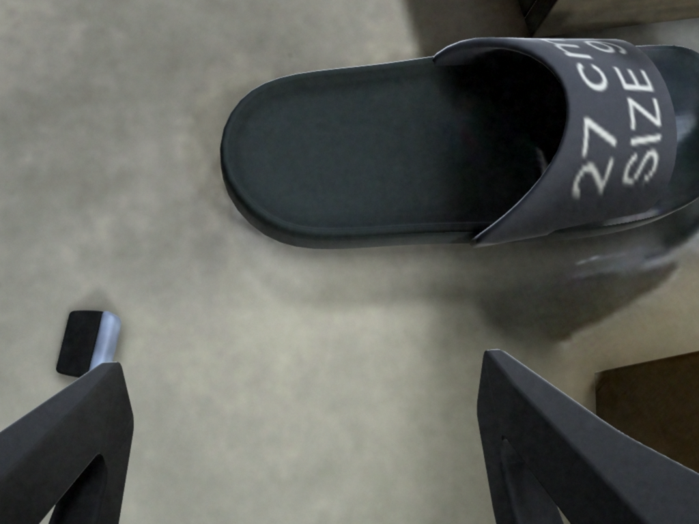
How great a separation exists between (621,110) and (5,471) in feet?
0.933

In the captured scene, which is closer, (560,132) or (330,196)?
(330,196)

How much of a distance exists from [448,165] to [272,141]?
85 millimetres

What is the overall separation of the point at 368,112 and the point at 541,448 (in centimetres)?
25.9

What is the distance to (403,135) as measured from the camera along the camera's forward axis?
32.4cm

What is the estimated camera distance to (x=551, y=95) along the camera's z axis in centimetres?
34.2

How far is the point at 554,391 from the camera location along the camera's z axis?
0.293 feet

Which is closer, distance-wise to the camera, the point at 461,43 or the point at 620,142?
the point at 620,142

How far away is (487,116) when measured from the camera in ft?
1.093

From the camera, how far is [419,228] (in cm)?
30.4

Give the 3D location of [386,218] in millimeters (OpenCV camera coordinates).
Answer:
(17, -20, 309)

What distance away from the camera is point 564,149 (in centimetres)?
27.9

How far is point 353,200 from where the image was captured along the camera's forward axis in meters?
0.310

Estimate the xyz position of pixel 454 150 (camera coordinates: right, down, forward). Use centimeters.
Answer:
(5.2, -5.5, 32.6)

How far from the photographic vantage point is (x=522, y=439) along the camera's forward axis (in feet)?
0.295

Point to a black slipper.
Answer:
[439,177]

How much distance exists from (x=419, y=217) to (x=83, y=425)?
0.775 feet

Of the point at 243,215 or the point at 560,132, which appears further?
the point at 560,132
